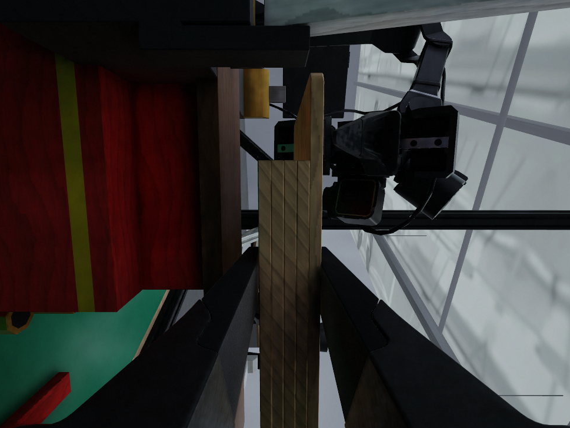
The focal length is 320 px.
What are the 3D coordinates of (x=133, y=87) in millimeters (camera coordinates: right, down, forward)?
(-60, -50, 124)

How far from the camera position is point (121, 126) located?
0.117 metres

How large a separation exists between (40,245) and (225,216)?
66mm

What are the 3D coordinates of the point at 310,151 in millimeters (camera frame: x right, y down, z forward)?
(8, -19, 96)

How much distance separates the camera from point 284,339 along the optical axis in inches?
4.06

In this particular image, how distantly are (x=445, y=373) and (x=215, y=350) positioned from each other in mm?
44

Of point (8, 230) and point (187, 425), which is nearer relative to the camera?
point (187, 425)

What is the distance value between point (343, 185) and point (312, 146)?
26.6 cm

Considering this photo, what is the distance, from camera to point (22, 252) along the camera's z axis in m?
0.110

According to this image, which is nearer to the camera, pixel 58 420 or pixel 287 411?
pixel 287 411

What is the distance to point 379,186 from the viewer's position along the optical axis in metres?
0.336

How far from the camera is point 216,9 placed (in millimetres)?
73

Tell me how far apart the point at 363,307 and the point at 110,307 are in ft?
0.297

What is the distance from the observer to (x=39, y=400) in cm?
20.1

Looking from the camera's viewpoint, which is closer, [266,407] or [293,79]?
[266,407]

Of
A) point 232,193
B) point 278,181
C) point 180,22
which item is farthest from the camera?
point 232,193

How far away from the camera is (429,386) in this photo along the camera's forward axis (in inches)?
2.16

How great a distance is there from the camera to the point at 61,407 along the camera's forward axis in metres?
0.234

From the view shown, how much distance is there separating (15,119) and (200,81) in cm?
6.2

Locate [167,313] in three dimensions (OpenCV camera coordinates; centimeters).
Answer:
(-16.5, 14.0, 44.0)

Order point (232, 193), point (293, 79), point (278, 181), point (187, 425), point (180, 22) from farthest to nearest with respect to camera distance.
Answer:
1. point (293, 79)
2. point (232, 193)
3. point (278, 181)
4. point (180, 22)
5. point (187, 425)

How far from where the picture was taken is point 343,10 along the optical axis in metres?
0.071

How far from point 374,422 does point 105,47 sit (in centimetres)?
11.4
